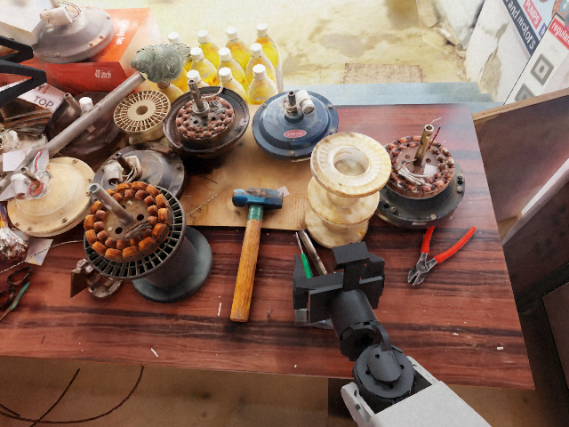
<question>Compute the depth of the cream motor housing at (50, 205) in camera coordinates. Use centimetres. Leave out the unit.</question>
<answer>73.0</answer>
<question>Guess how far the cream plastic spool at (348, 195) is from the lens. Use centimetres. Leave out the unit.</question>
<answer>54.9</answer>
<question>Estimate how far from the lens the copper wound stator at (108, 245) is. Use centimetres. Leave out the unit.</question>
<answer>53.7</answer>
<question>need distance the blue motor housing at (321, 116) to the cream motor housing at (50, 205)
Use centimetres. Leave out the unit.</question>
<answer>56.2</answer>
<question>What's the z-distance of the blue motor housing at (321, 116) from the camera (centimetres)? Leave out the unit.</question>
<answer>78.9</answer>
<question>Determine the distance from pixel (487, 154) to the cream plastic spool at (348, 195). Use centimetres. Leave out the unit.</question>
<answer>70.5</answer>
